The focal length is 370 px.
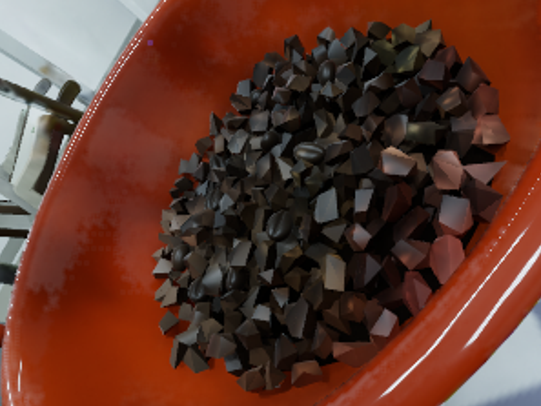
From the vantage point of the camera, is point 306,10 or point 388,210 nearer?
point 388,210

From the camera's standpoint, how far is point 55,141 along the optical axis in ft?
4.341

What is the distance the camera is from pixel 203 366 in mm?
102

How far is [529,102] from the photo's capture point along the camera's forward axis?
70mm

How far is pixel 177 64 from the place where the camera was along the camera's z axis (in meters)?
0.157

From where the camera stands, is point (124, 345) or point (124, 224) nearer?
point (124, 345)

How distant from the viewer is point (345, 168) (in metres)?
0.104

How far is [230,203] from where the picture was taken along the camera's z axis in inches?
4.72

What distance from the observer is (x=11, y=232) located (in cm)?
127.7

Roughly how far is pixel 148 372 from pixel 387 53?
0.112 meters

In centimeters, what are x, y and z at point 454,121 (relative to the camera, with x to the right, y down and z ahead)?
(4.6, -2.0, 8.8)

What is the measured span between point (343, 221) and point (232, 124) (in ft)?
0.211

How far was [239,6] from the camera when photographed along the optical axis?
14.7 cm

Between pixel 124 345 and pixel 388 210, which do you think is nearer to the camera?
pixel 388 210

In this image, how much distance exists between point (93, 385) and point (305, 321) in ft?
0.174

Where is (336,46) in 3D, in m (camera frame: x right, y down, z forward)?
(0.022, -0.049, 0.122)

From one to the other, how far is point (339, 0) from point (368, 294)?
10.1cm
